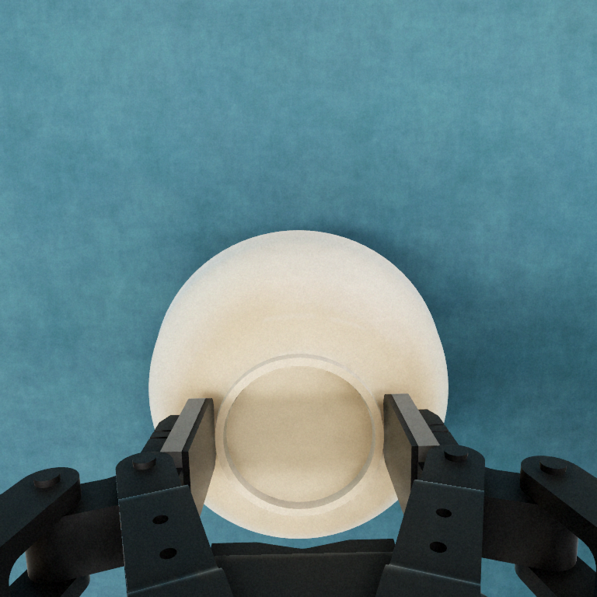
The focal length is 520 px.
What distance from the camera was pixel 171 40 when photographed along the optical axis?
0.230 m

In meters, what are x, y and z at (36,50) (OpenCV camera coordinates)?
(-0.115, -0.109, 0.230)

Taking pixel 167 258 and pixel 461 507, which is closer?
pixel 461 507

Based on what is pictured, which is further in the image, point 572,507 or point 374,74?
point 374,74

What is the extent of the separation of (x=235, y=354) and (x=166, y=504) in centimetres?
7.2

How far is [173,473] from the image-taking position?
10.9 cm

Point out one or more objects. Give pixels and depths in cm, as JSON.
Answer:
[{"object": "cream bowl", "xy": [256, 347], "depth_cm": 15.7}]

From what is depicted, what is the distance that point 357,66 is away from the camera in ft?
0.765

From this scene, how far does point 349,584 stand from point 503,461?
21.6 cm

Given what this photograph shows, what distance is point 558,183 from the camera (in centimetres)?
24.3

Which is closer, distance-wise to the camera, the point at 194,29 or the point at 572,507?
the point at 572,507

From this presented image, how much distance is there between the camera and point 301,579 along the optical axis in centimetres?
7.9

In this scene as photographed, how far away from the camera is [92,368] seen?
25.5cm

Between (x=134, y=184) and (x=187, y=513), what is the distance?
187 millimetres

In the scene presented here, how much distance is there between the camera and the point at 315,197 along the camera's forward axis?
243mm

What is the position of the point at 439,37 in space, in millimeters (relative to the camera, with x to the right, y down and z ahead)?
(62, -116, 232)

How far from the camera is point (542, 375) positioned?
259 millimetres

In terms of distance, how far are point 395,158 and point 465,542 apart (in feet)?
0.632
